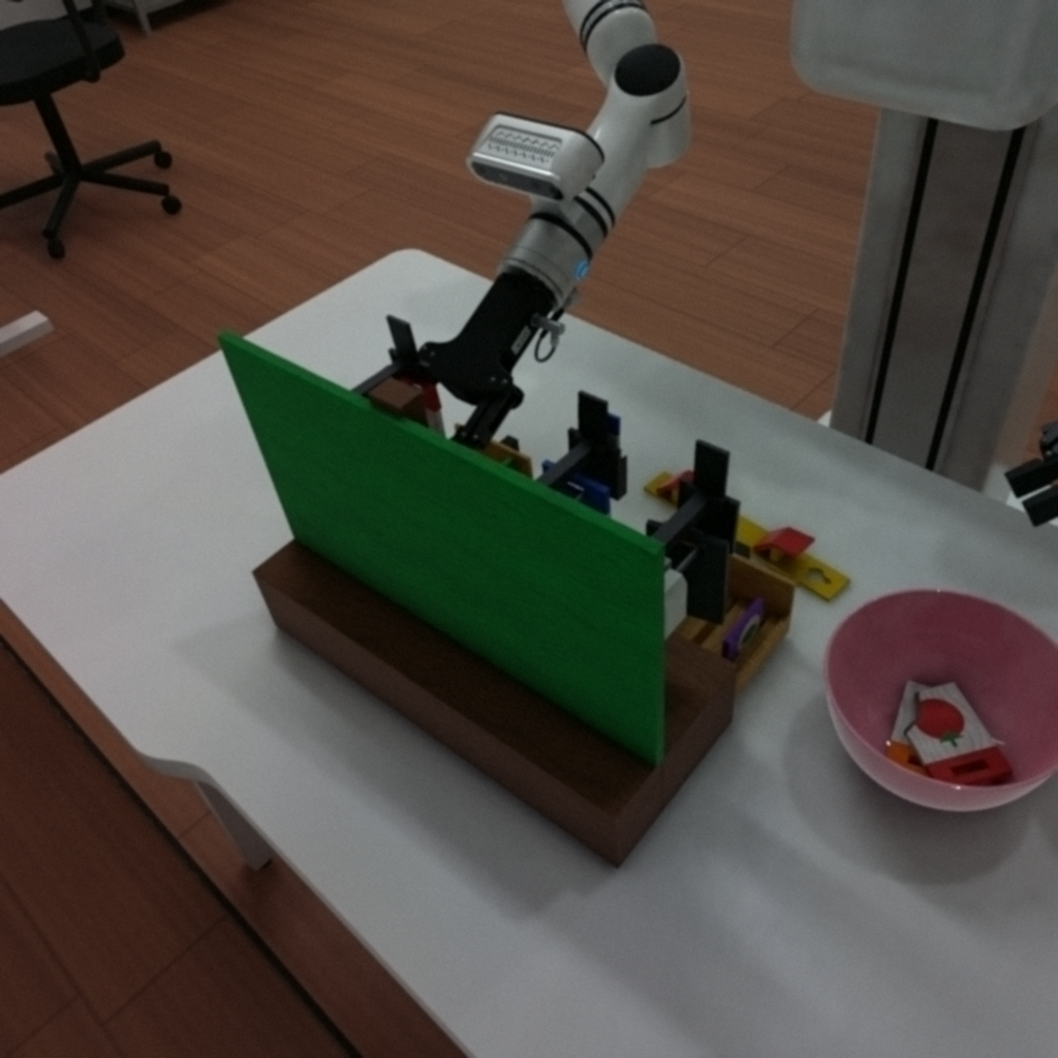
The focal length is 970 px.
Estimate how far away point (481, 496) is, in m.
0.52
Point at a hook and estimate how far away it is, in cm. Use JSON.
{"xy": [592, 458], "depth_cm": 57.6}
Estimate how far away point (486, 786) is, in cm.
65.0
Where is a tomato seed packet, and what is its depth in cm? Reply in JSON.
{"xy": [940, 720], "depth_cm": 62.5}
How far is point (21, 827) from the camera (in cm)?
151.1
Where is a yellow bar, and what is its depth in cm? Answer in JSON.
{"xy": [776, 550], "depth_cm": 75.1}
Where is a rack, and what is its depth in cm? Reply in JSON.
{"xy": [535, 596], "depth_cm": 54.5}
